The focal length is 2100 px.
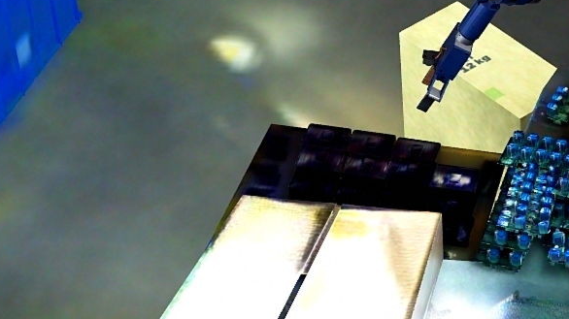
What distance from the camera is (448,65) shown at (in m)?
4.232

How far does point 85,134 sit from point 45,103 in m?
0.190

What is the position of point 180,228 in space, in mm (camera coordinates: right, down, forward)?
(-268, 177, 5395)

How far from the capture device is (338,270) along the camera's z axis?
4004 millimetres

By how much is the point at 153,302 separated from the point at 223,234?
3.725ft

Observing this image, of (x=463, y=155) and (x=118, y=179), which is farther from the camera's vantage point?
(x=118, y=179)

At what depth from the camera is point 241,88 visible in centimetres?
580.1

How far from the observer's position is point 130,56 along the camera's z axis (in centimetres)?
594.7

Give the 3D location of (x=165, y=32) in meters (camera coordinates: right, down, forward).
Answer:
(-0.341, -0.364, 6.019)

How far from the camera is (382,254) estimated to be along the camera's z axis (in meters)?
4.024

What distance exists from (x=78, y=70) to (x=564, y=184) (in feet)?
7.016

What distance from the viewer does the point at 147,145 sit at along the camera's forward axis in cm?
564.9

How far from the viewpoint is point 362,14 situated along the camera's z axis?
6.013m

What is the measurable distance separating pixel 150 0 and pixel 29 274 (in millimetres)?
1153

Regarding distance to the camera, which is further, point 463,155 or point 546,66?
point 546,66

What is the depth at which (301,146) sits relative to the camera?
444.9cm
